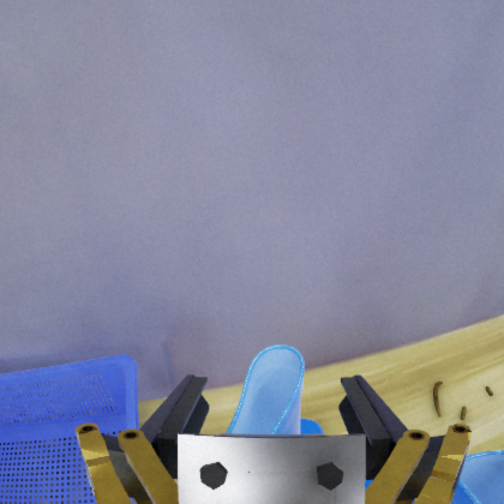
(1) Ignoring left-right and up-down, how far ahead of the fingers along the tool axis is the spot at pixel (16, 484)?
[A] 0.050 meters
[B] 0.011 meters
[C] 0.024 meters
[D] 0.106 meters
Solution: [D]
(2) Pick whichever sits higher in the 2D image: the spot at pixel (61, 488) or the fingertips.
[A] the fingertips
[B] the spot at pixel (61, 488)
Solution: [A]
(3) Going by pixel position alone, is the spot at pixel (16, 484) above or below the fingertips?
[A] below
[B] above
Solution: [A]
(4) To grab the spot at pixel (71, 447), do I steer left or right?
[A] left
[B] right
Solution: [A]
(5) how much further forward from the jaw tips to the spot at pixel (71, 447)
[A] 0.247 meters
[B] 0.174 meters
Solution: [B]
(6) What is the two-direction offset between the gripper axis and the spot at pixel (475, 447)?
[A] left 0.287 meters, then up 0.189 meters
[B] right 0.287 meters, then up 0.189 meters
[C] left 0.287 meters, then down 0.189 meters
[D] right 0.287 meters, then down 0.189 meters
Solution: [D]
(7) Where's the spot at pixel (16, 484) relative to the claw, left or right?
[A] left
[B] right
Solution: [A]
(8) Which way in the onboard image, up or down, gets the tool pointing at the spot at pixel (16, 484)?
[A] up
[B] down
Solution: [B]
